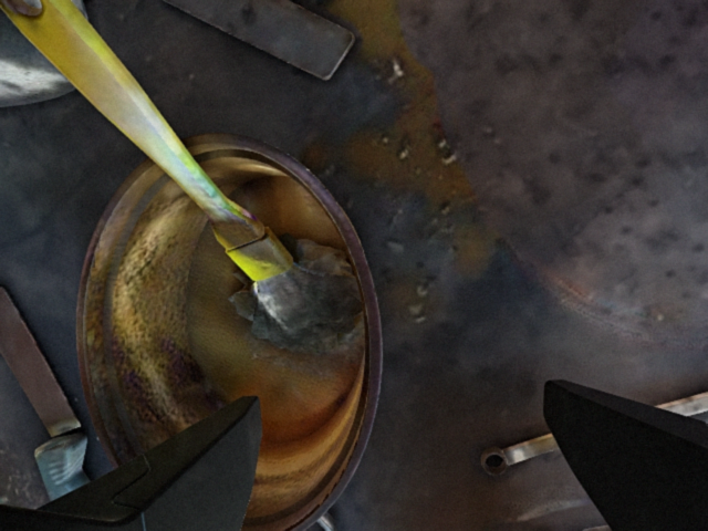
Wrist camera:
Input: Give me the direct distance from the knife at column 32, row 367 to the spot at column 597, row 485.
A) 132 millimeters B) 197 millimeters C) 292 millimeters
Output: C
Input: Report the point-to-point distance between the yellow brush at column 300, row 294 and the small wrench at column 538, row 446.
A) 140 millimeters B) 278 millimeters
Output: A
Input: Checking: how far is the knife at column 32, row 367 from my camera right now?
A) 97 millimeters B) 157 millimeters C) 60 millimeters D) 254 millimeters
Output: D
